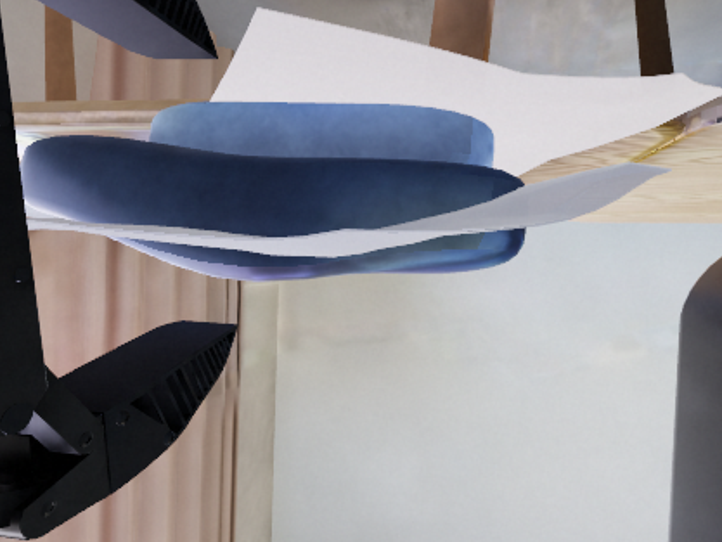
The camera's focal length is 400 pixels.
which is deeper the spot at [374, 127] or the spot at [700, 511]
(1) the spot at [374, 127]
(2) the spot at [700, 511]
Answer:
(1) the spot at [374, 127]
How far does the spot at [32, 466] sit from the spot at [288, 225]?
(1) 0.09 meters
(2) 0.27 meters
(3) 0.46 meters
(4) 0.16 meters
Answer:
(1) 0.09 meters
What distance is the spot at [288, 225] from the camera at?
(1) 0.15 meters
(2) 0.06 meters
(3) 0.04 meters
(4) 0.09 meters
Answer:
(1) 0.15 meters
Need depth of the spot at [32, 478] from the camera.
(1) 0.14 meters
(2) 0.10 meters
Answer:
(2) 0.10 meters
Quick one: depth of the spot at [32, 466]?
(1) 0.15 meters
(2) 0.10 meters
Answer:
(2) 0.10 meters
How far would I have to move to get from the spot at [700, 511] to the spot at [32, 478] in a straight line?
(1) 0.09 meters
(2) 0.18 meters
Answer:
(2) 0.18 meters
Camera-wise, the spot at [54, 378] or the spot at [158, 163], which is closer?
(1) the spot at [54, 378]
(2) the spot at [158, 163]
Answer:
(1) the spot at [54, 378]
